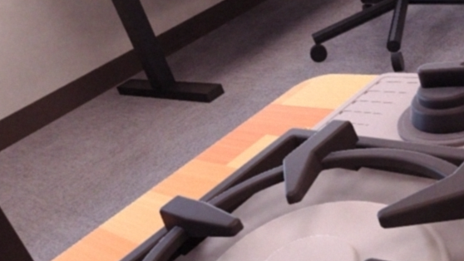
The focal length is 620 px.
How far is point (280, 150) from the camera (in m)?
0.249
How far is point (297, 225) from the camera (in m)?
0.200
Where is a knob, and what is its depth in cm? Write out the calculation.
Location: (456, 100)
Edges: (457, 61), (457, 131)
Apparent size = 131 - 61 = 70 px
Physical size ≈ 2.7 cm
Depth = focal length * physical size / apparent size = 620 * 2.7 / 70 = 23.9 cm
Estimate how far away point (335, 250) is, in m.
0.178
